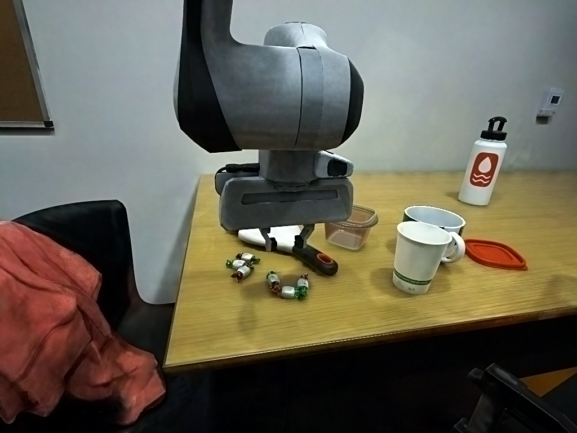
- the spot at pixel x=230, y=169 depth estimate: 38 cm
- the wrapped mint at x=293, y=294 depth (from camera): 48 cm
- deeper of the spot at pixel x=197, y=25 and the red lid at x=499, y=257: The red lid at x=499, y=257
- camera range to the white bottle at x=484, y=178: 93 cm
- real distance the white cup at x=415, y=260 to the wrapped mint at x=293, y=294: 21 cm
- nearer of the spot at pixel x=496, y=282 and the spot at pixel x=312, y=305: The spot at pixel x=312, y=305
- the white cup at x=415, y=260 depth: 48 cm
